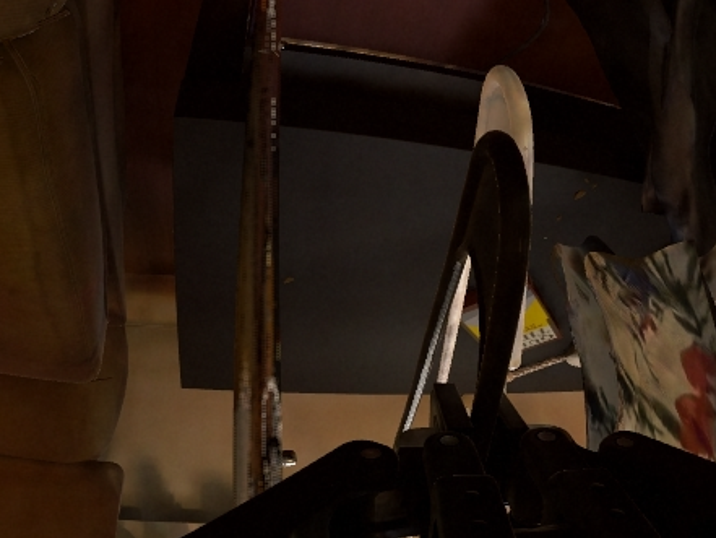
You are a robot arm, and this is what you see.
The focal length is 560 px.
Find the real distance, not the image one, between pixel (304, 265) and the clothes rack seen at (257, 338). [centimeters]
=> About 30.8 cm apart.
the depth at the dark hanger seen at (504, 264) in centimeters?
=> Around 11.4 cm.
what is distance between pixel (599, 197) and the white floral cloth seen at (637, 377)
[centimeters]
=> It's about 24.5 cm.
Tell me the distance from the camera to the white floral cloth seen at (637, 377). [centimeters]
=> Estimated at 34.8 cm.
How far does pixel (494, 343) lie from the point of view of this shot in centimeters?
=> 12.4 cm from the camera.
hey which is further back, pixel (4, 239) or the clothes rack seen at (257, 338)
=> The more distant is pixel (4, 239).
